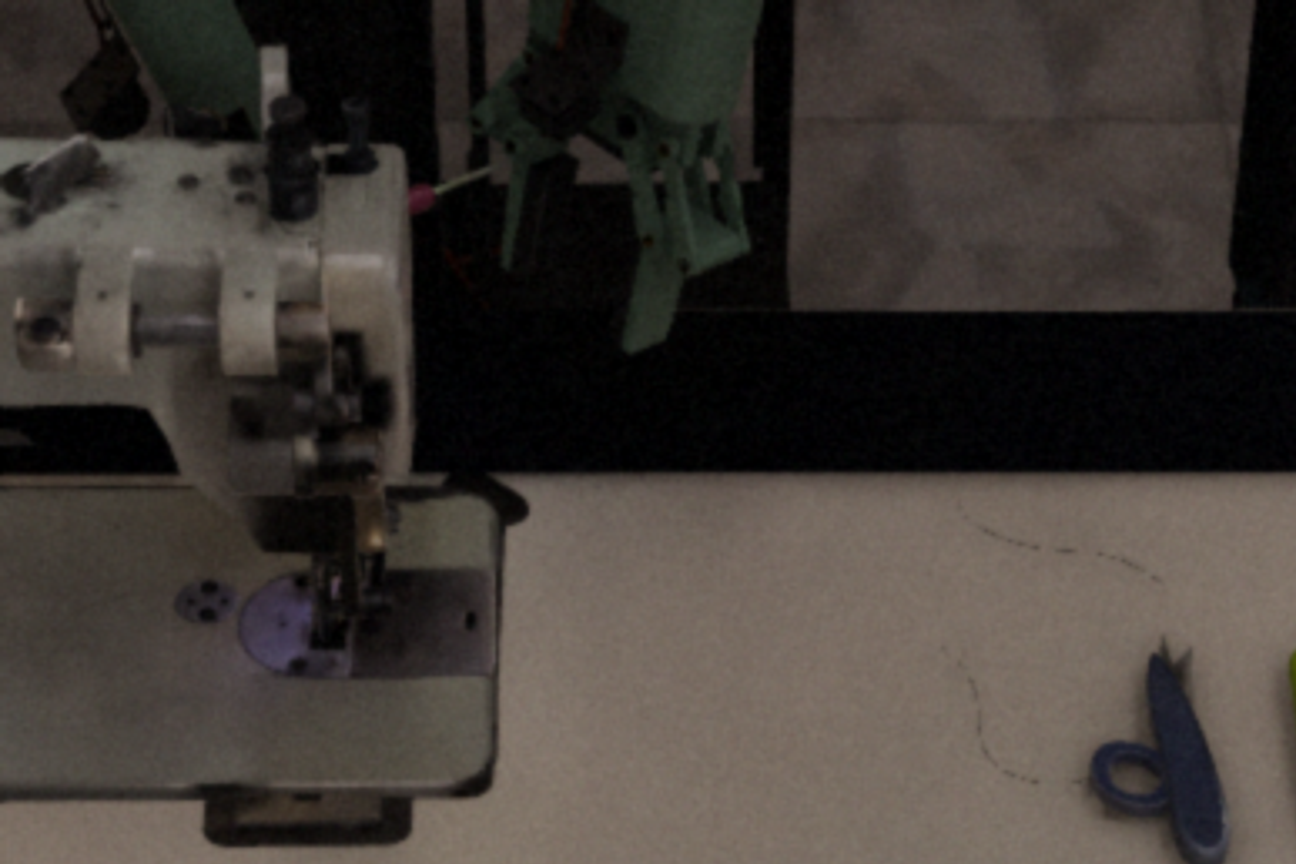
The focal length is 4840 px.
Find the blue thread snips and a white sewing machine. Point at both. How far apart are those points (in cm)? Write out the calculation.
Blue thread snips: at (1180, 795), depth ~ 187.7 cm
White sewing machine: at (309, 363), depth ~ 179.1 cm
Difference in the image plane ~ 36.1 cm
Depth difference = 187.7 - 179.1 = 8.6 cm
Distance = sqrt(difference in the image plane**2 + depth difference**2) = sqrt(36.1**2 + 8.6**2) = 37.1 cm
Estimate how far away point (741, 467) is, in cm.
201.7
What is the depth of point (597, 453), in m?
2.02
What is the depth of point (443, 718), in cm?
190.2
